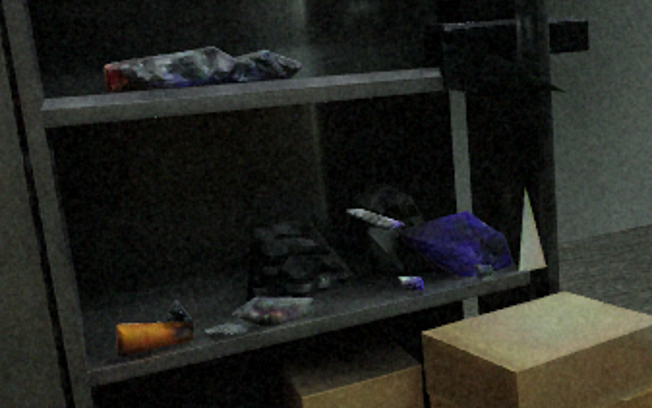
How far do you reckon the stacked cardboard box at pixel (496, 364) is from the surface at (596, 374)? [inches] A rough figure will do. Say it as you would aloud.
seven inches

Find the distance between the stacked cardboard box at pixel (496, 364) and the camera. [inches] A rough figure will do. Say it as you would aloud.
forty-five inches

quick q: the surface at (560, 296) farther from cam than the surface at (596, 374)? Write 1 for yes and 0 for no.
1

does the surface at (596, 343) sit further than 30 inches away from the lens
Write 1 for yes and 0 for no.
1

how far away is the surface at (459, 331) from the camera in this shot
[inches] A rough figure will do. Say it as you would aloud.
fifty-one inches

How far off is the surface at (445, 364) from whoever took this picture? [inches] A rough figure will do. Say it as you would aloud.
fifty inches

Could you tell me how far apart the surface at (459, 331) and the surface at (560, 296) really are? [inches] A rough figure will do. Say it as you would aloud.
nine inches

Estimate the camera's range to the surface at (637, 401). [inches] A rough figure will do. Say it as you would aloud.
forty-eight inches

